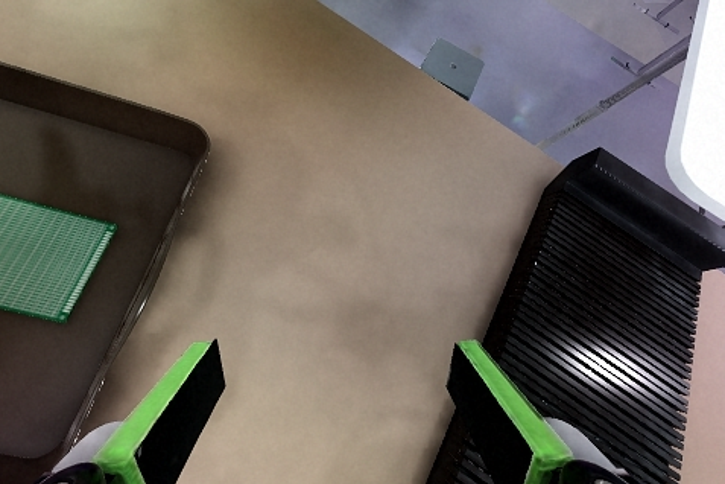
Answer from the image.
- How far is pixel (x=313, y=172) from my fingertips? Answer in m. Reply in plain English.
- 0.183 meters, roughly.
- How far past the fingertips, in the pointing direction, is pixel (x=373, y=139)? Answer in m. Reply in plain English.
- Roughly 0.203 meters ahead of the tips.
- how should the end effector move to reach pixel (x=405, y=137), relative to itself
Answer in m. Reply in plain English.
- Travel 0.081 meters right, 0.106 meters up and 0.211 meters forward.
- What left-right and up-down translation of the end effector aligns it with pixel (x=373, y=139), leaving depth alone? Answer in m. Reply in plain English.
- Move 0.043 meters right and 0.103 meters up to align with pixel (x=373, y=139).
